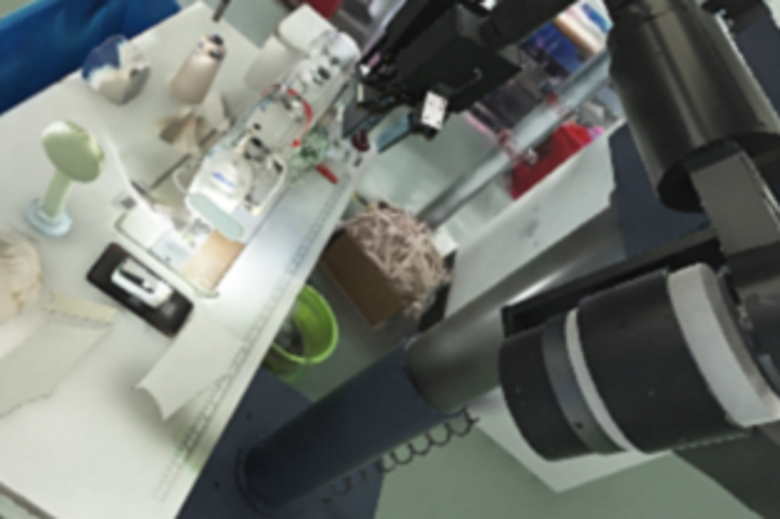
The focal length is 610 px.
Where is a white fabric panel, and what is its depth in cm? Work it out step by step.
Location: (16, 371)
Edges: (20, 343), (54, 388)
Apparent size = sqrt((54 - 20)^2 + (388 - 343)^2) = 56 px
Physical size: about 7.1 cm
Distance from the camera = focal length * physical size / apparent size = 610 * 7.1 / 56 = 77.3 cm
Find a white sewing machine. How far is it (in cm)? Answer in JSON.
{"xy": [296, 85], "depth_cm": 103.9}
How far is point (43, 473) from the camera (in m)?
0.693
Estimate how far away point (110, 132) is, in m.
1.039
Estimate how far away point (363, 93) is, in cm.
70.7
